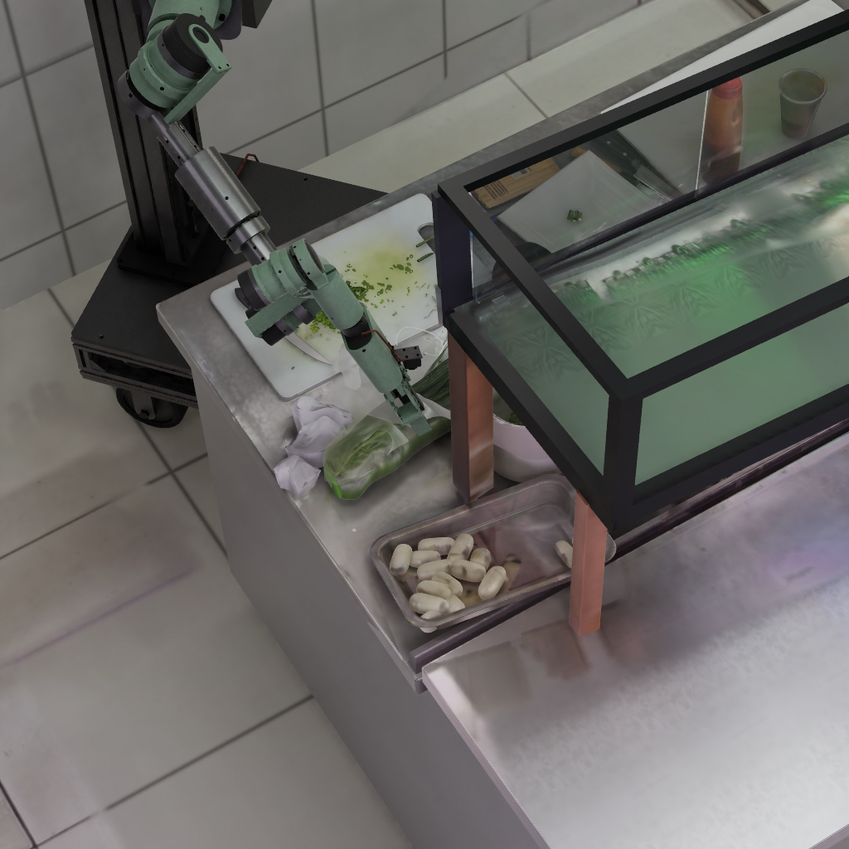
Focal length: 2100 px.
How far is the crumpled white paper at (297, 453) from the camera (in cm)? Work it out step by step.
Actual size ≈ 14.3 cm
Edge pixels: (278, 485), (328, 403)
Size in pixels = √((328 − 278)² + (485 − 403)²) = 96 px
Distance = focal length × actual size / size in pixels = 2100 × 14.3 / 96 = 312.8 cm
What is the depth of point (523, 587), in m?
2.947
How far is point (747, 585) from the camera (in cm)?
298.2
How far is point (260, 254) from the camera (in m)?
3.081
